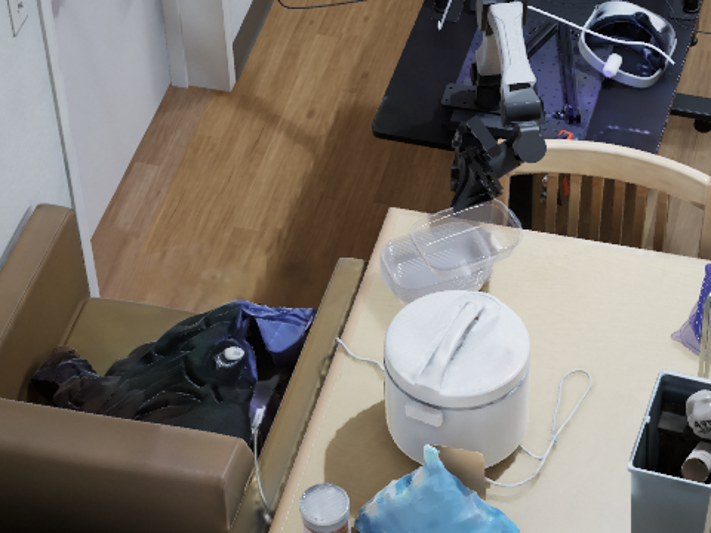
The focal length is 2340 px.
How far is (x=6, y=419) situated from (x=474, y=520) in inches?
35.42

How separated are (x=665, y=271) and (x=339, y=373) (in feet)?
2.254

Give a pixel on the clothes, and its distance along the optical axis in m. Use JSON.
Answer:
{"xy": [171, 370], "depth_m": 4.703}

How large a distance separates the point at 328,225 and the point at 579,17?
96.4 cm

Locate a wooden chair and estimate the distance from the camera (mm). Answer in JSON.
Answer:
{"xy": [603, 163], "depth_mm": 4704}

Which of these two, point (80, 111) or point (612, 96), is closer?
point (612, 96)

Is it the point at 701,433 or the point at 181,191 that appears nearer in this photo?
the point at 701,433

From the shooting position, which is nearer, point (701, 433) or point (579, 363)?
point (701, 433)

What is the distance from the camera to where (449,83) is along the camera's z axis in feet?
16.354

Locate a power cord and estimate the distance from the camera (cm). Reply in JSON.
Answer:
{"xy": [553, 440], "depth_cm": 429.2}

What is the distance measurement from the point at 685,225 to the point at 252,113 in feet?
3.846

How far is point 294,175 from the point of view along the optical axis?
5938mm

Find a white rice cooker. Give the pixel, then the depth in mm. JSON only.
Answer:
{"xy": [476, 400], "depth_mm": 4094}

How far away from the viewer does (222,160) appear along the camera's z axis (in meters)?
5.984

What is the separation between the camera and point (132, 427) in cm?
428.8

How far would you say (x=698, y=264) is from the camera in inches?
181.44

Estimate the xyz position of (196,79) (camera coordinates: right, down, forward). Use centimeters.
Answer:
(-41.9, -49.3, 616.2)

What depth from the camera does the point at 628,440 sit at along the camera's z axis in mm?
4307

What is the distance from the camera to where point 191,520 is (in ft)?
14.069

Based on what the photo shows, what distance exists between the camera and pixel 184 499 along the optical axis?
423.9 cm

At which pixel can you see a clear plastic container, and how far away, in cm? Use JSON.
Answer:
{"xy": [477, 247], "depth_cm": 449.2}

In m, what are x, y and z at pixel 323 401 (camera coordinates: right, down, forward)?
(-0.060, 0.255, 4.397)
